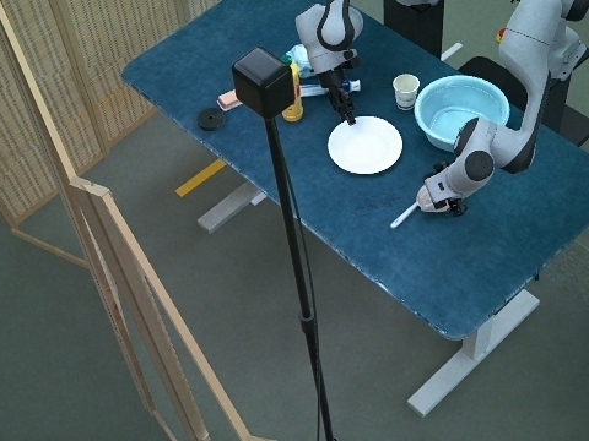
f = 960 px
How far does the camera sit from the paper cup at (403, 85)? In meters, please. Round it. Just the number. Answer: 2.8
Is the dark round disc at (205, 120) further away from the camera than the surface at (438, 45)? True or false? Answer: False
For this image, determine the depth of the surface at (346, 41). In meters, please. Round it. Just the number. Answer: 2.6
Which one is more distant from the lens: the surface at (453, 132) or the surface at (479, 60)? Answer: surface at (479, 60)
What is the depth value of the white round plate at (362, 152)? In meters, please. Round it. Just the number. Answer: 2.7
